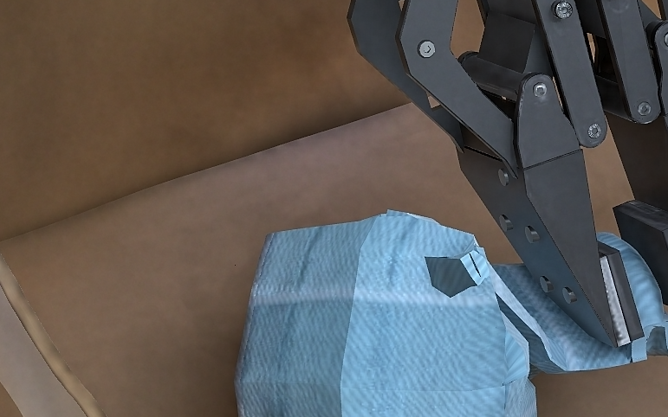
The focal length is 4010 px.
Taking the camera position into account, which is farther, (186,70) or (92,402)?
(186,70)

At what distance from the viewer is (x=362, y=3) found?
826 mm

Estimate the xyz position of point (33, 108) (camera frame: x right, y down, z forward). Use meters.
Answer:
(-0.069, -0.023, 0.916)

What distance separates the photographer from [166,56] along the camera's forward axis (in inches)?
36.43

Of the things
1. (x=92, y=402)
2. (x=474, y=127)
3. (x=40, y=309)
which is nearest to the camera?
(x=92, y=402)

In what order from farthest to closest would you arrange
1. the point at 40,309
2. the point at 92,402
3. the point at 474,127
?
the point at 40,309, the point at 474,127, the point at 92,402

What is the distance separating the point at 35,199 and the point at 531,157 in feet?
0.541

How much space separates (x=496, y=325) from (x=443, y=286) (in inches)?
0.53

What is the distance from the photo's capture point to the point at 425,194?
0.945 metres

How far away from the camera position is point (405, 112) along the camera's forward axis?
38.05 inches

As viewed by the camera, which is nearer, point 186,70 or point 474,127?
point 474,127

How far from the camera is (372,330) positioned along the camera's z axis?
82.3 centimetres

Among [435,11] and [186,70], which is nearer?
[435,11]

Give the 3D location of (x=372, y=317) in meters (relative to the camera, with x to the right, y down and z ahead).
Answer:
(0.008, 0.022, 0.823)

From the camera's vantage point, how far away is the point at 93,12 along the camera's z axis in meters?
0.907

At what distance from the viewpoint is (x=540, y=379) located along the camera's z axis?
35.44 inches

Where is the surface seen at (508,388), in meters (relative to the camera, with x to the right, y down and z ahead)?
(0.035, 0.037, 0.818)

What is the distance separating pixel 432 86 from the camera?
0.804 meters

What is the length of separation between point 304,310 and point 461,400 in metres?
0.042

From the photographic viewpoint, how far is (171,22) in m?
0.920

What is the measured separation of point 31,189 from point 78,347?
43 mm

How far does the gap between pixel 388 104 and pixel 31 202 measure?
0.093 meters
